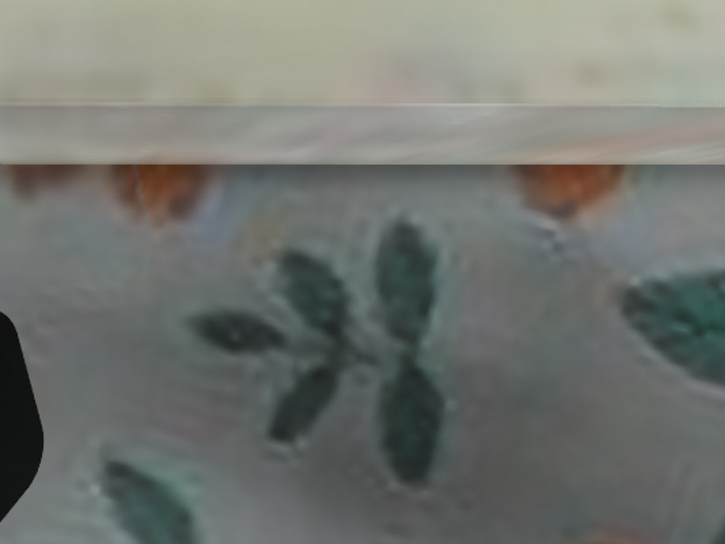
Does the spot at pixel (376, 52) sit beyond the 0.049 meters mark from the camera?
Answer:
yep
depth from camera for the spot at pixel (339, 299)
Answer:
0.127 meters
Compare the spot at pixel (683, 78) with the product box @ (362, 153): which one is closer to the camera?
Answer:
the spot at pixel (683, 78)
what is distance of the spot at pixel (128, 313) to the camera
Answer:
0.129 meters
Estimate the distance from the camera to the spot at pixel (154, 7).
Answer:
0.075 meters
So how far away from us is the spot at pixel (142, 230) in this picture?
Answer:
0.129 meters
